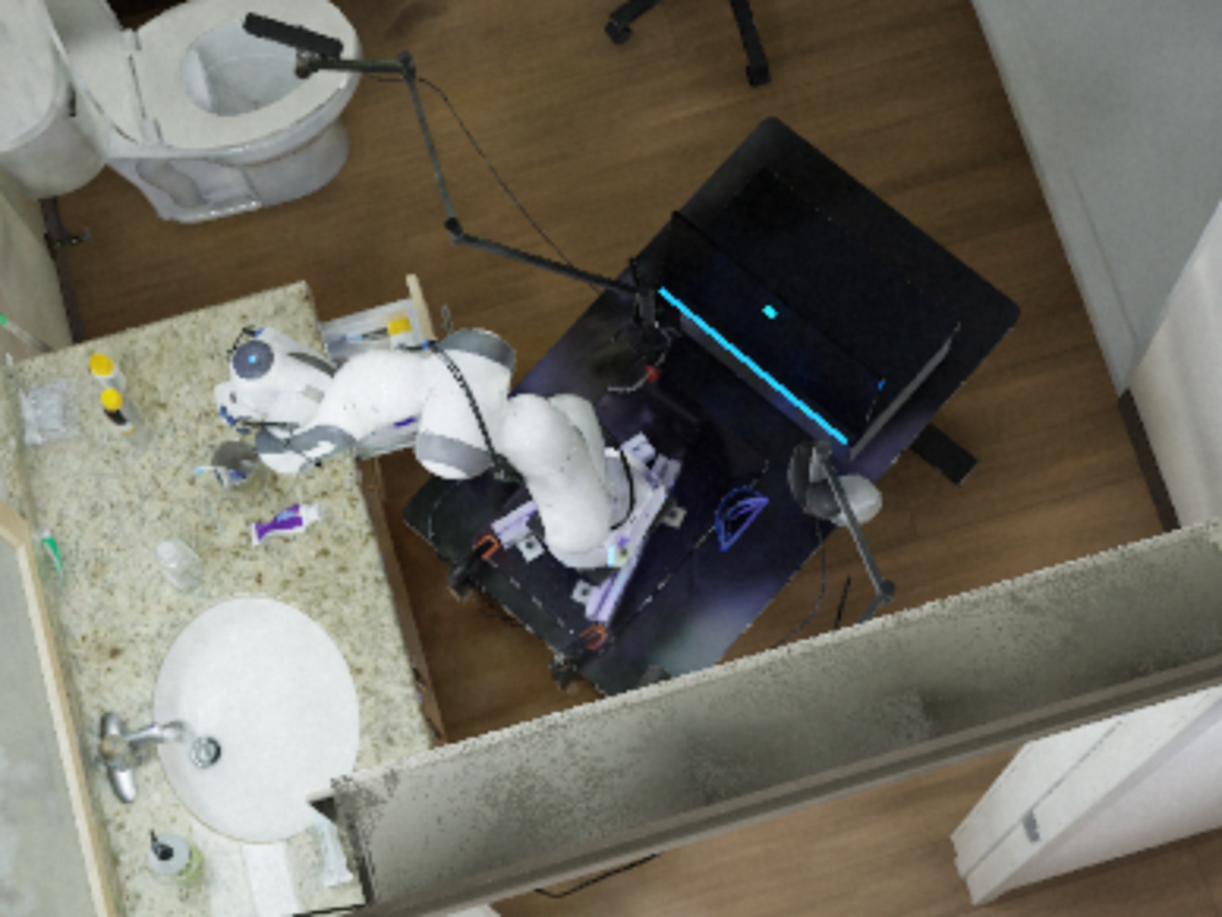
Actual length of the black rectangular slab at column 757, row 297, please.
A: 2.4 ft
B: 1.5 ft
B
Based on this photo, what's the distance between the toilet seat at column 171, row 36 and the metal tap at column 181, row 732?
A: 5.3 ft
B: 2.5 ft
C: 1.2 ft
A
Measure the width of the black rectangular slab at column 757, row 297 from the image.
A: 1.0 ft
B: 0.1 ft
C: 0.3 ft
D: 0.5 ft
A
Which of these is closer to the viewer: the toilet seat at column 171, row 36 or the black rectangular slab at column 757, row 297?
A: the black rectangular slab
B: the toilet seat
A
